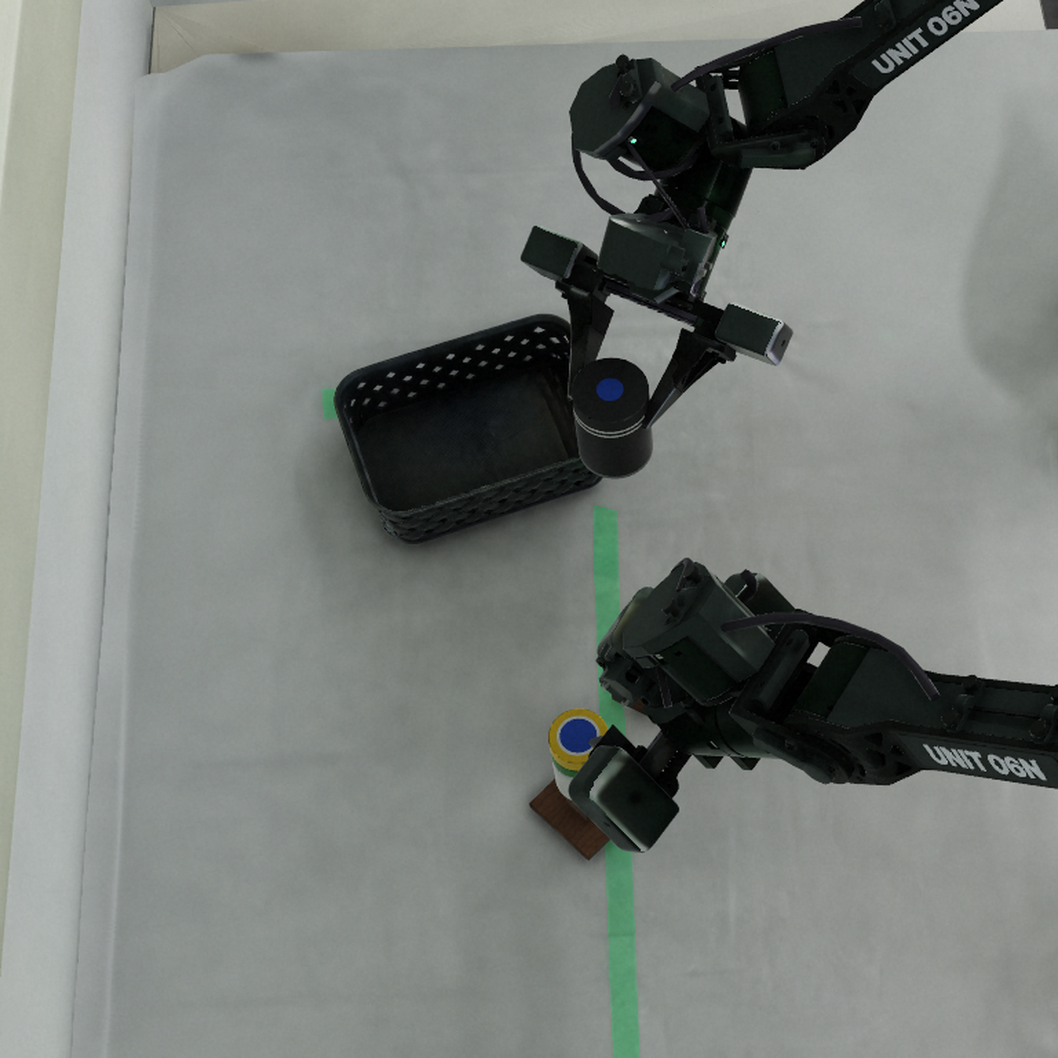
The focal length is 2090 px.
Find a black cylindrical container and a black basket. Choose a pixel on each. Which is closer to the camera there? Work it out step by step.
Black cylindrical container: pixel (601, 420), depth ≈ 138.1 cm
Black basket: pixel (488, 423), depth ≈ 166.1 cm
Compare the depths: 138.1 < 166.1
Closer to the camera: black cylindrical container
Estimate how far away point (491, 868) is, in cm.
148.3
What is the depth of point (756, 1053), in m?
1.42
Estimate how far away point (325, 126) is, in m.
1.82
